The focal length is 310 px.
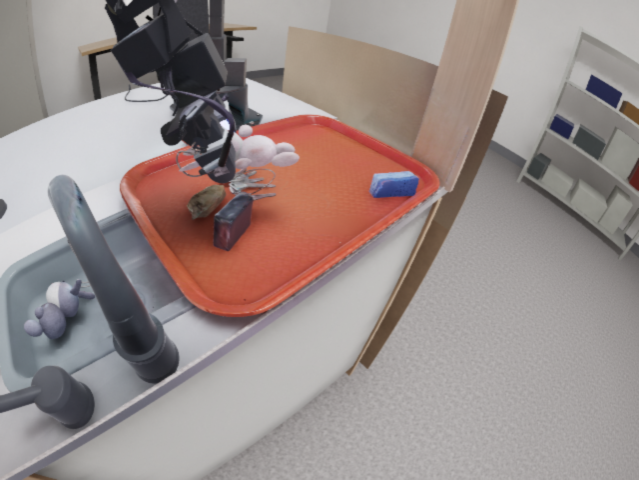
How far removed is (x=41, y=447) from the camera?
0.426 feet

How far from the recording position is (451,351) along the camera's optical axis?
1074 millimetres

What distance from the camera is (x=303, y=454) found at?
0.76 m

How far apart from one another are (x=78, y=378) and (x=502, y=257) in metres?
1.83

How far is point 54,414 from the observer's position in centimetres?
13.2

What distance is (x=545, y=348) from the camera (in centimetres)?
110.4

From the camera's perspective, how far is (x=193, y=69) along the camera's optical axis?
0.20m

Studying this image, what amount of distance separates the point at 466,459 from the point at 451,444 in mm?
81

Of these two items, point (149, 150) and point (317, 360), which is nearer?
point (149, 150)

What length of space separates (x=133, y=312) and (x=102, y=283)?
2.8 centimetres

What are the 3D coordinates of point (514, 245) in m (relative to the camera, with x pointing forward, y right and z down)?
(1.633, 1.195, 0.034)

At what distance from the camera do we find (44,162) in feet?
1.33

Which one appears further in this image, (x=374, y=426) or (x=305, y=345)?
(x=374, y=426)

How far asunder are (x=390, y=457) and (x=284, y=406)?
1.440ft

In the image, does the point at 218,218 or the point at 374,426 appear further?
the point at 374,426

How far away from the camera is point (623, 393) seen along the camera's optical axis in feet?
2.93

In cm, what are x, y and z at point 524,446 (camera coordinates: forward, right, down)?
(77.6, 75.2, 75.5)
